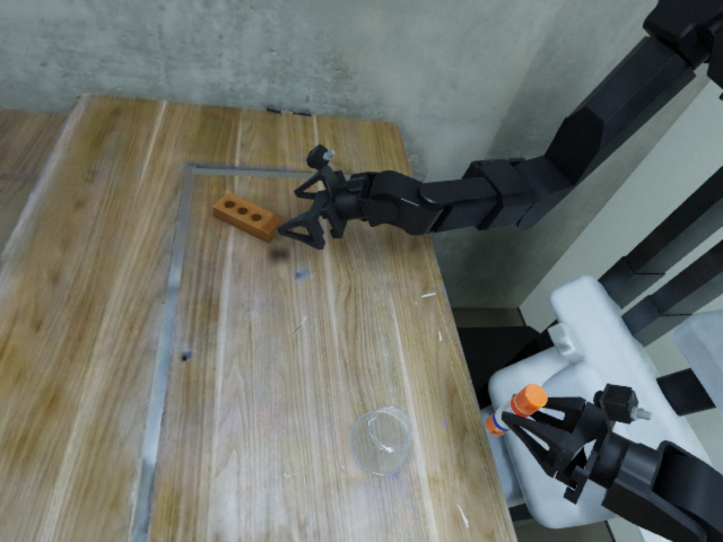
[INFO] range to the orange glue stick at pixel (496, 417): 53 cm
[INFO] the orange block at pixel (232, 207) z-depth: 81 cm
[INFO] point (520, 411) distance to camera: 48 cm
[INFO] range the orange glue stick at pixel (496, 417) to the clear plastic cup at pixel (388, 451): 14 cm
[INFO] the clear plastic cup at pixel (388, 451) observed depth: 54 cm
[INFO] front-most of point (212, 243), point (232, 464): point (232, 464)
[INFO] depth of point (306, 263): 78 cm
